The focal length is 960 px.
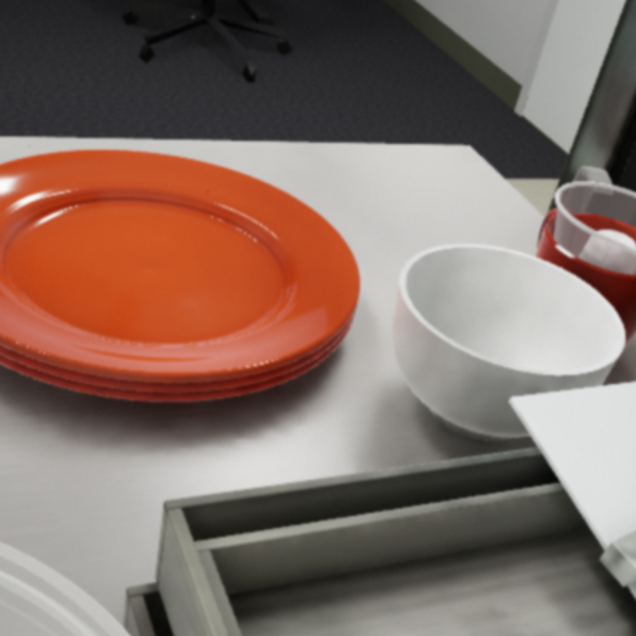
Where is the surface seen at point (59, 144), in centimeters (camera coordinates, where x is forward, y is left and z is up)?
(75.6, 19.8, 13.2)

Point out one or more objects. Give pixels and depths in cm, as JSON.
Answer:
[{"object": "red plate", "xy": [84, 278], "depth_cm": 57.8}, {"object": "white bowl", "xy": [450, 327], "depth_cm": 59.5}]

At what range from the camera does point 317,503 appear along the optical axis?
0.37 m

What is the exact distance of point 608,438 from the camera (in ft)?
1.38

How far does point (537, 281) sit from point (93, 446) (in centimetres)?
28.0

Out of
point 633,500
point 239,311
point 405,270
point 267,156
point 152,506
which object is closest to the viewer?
point 633,500

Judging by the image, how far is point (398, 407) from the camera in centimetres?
55.7

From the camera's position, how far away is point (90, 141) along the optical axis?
30.33 inches

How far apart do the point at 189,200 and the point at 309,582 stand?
0.36 m

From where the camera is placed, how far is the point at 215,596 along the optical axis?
0.32 metres

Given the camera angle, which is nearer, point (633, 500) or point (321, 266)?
point (633, 500)

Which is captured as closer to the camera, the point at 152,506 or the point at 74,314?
the point at 152,506

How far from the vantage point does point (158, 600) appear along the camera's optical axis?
1.208 ft

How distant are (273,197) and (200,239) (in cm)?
6.7

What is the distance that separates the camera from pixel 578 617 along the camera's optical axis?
378 mm

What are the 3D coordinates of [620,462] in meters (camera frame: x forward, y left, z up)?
(0.410, -0.131, -0.063)

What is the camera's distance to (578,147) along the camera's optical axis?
2.818ft

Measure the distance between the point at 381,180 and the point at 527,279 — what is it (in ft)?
0.83
